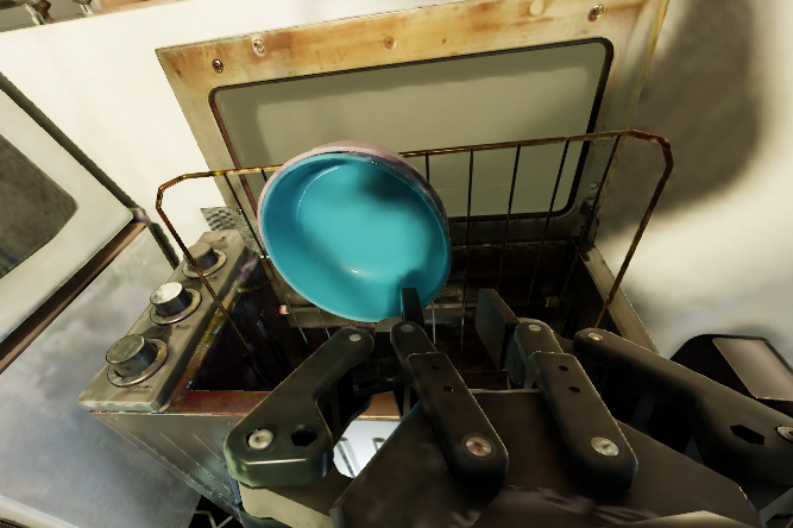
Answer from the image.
Measured from the fingertips, the surface at (x=700, y=131) is 34.9 centimeters away.
